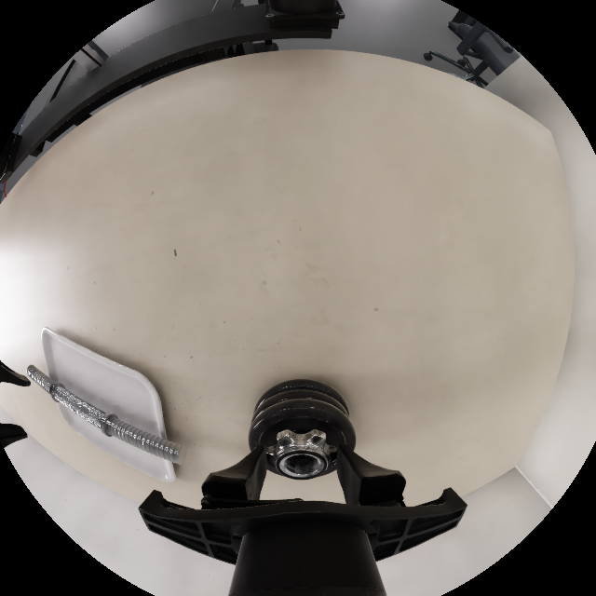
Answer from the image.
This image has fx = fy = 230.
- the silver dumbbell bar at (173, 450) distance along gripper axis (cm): 3.8
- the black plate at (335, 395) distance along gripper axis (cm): 3.7
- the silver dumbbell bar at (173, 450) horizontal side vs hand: left
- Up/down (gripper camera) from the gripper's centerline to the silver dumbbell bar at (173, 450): down
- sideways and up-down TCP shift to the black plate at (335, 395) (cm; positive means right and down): (+3.1, -4.1)
